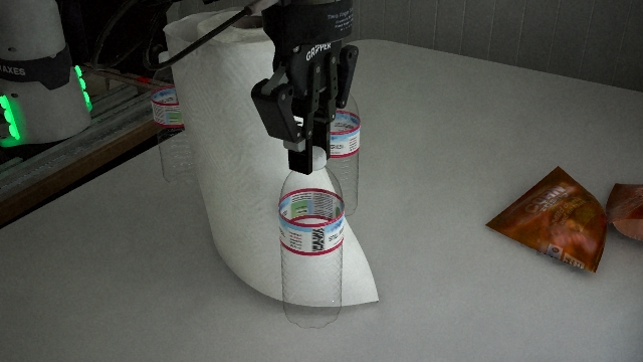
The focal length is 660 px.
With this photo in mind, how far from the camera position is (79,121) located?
1131 mm

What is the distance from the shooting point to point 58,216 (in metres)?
0.910

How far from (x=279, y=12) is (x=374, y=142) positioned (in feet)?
1.956

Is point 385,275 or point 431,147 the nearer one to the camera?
point 385,275

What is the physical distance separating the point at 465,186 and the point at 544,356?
0.338m

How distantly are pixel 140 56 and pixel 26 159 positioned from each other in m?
0.395

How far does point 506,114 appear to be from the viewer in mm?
1185

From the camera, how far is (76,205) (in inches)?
36.74

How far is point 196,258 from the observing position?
826 mm

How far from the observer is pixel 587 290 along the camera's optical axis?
771 millimetres

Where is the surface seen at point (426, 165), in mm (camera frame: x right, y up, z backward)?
(163, 24, -1026)

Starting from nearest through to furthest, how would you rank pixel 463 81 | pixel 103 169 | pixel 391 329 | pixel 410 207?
1. pixel 391 329
2. pixel 410 207
3. pixel 103 169
4. pixel 463 81

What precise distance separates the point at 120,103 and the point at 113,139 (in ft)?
0.429

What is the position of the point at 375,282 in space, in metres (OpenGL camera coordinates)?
(0.064, -0.120, -0.786)

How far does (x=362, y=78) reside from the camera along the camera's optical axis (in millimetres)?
1330

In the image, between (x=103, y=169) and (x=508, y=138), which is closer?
(x=508, y=138)

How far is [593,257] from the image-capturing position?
0.798 metres
